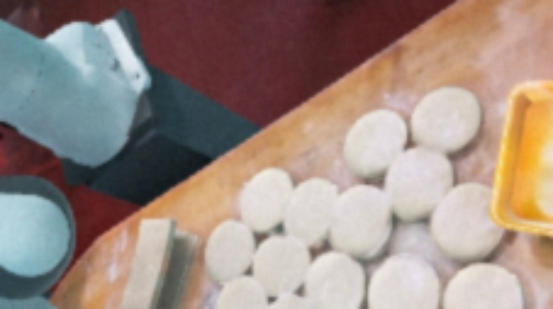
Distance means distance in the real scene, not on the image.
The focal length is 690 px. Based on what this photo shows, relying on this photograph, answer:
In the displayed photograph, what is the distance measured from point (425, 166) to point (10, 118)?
50.0 cm

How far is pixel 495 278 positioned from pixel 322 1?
1299mm

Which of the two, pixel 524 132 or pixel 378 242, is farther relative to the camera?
pixel 378 242

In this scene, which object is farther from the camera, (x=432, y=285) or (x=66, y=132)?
(x=66, y=132)

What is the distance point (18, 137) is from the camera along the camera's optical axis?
241.1cm

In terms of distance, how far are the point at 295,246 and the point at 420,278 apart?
146mm

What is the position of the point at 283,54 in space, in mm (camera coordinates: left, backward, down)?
(-21, -1801, -256)

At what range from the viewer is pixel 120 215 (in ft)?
6.494

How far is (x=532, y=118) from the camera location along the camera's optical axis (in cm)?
59.5

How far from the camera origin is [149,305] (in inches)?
29.92

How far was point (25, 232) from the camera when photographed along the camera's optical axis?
1.779 feet

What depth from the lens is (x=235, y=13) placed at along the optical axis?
1.960 metres

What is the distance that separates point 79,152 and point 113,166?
0.051 metres

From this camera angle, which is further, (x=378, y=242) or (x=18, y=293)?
(x=378, y=242)

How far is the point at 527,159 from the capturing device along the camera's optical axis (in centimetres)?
58.5

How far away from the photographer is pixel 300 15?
1.808 m

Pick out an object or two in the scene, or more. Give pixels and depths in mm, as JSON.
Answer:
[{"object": "dough strip", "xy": [154, 268], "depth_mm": 772}]

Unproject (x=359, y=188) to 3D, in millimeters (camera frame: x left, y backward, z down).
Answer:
(-84, -690, 35)
